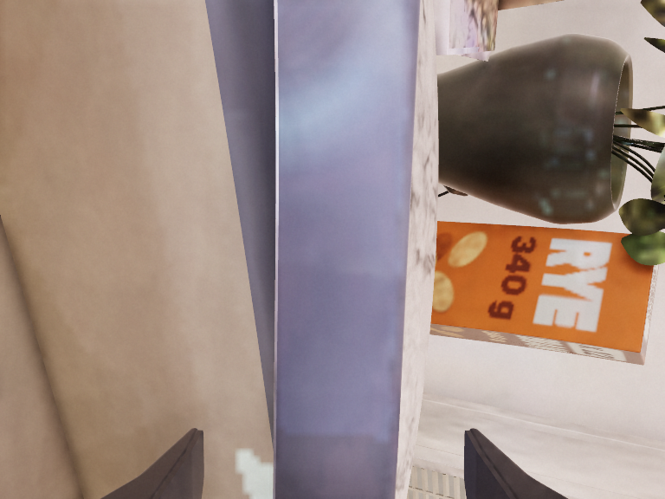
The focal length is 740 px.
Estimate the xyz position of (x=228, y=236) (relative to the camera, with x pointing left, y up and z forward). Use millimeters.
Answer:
(27, 3, 190)

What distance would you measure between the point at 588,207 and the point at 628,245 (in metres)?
0.048

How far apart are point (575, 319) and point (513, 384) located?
2.131 ft

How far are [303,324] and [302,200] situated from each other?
27 millimetres

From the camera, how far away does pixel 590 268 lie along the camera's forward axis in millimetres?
656

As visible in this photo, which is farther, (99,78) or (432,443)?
(432,443)

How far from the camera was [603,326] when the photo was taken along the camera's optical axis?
622 millimetres

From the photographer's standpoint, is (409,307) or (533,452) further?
(533,452)

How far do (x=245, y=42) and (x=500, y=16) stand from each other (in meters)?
0.918

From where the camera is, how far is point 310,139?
0.149m

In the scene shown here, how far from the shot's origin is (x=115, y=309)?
0.726ft

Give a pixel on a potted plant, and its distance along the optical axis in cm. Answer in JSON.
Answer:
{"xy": [554, 129], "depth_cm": 63.7}

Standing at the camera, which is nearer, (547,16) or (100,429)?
(100,429)

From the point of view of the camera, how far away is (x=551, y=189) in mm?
654

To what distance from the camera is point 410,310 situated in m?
0.574

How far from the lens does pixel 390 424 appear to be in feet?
0.521

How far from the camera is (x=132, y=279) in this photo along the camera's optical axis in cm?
21.3

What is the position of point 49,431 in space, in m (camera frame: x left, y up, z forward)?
(0.097, -0.063, 0.255)
